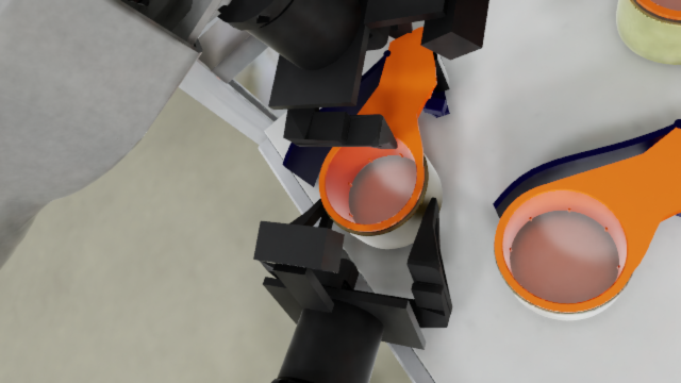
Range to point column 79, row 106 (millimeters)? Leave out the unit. 246
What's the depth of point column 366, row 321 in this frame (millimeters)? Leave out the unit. 339
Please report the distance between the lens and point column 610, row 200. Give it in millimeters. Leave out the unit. 324
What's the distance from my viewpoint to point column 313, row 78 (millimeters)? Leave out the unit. 328
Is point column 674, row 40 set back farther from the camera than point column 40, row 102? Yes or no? Yes
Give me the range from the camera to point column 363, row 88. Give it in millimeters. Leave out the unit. 424
